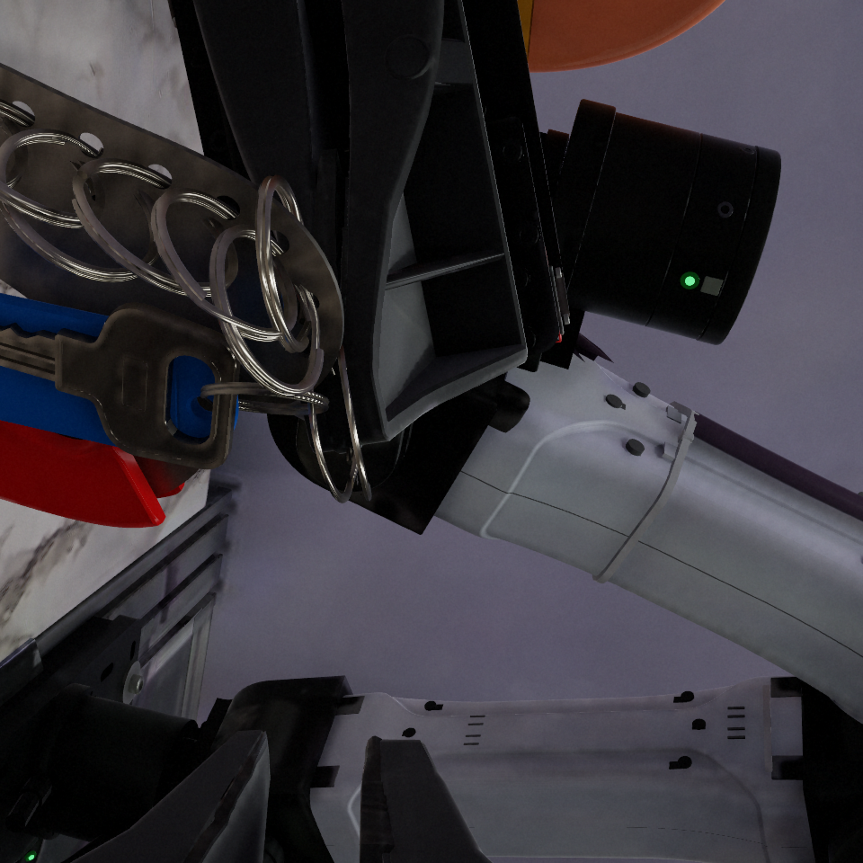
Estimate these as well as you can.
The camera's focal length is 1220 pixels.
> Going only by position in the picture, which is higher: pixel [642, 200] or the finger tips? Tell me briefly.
Pixel [642, 200] is higher in the picture.
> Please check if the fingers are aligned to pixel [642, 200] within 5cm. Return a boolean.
False
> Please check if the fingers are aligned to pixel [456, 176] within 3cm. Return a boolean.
True
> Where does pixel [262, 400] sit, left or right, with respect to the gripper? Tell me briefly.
Left.
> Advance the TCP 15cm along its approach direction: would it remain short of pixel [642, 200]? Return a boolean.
True
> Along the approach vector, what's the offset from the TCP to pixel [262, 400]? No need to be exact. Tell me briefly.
Roughly 6cm.
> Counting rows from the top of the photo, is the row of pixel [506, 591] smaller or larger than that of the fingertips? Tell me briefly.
The row number is smaller for pixel [506, 591].
